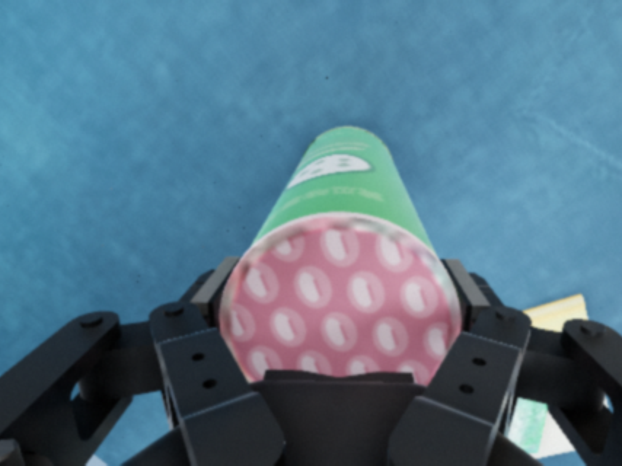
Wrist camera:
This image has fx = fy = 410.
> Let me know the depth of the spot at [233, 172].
0.340 metres
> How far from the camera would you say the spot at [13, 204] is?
0.365 metres
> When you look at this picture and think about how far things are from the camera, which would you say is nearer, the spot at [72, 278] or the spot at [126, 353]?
the spot at [126, 353]
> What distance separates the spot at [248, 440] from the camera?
0.059 metres
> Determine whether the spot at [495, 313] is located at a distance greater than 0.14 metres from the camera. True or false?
false
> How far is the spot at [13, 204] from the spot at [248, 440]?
0.395 metres
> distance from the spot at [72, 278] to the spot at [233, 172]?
0.183 metres
